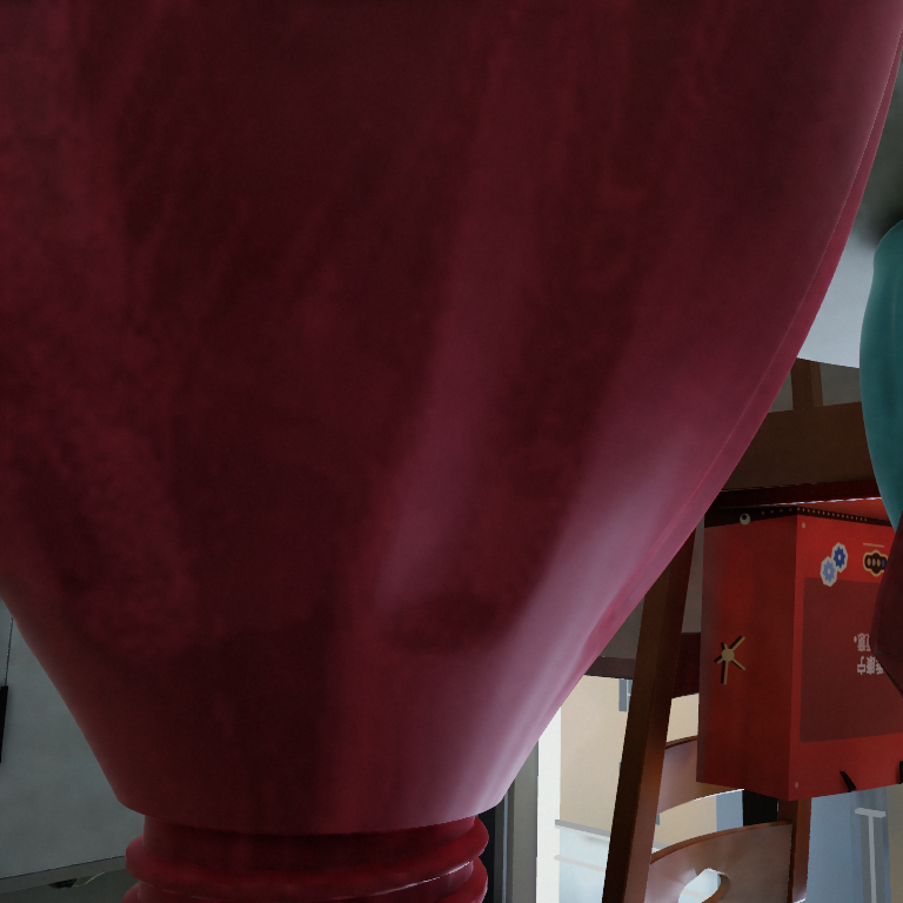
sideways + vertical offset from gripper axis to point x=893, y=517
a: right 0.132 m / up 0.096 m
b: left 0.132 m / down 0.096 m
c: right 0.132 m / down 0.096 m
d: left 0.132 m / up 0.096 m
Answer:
c
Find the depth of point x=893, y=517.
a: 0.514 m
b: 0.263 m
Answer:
b
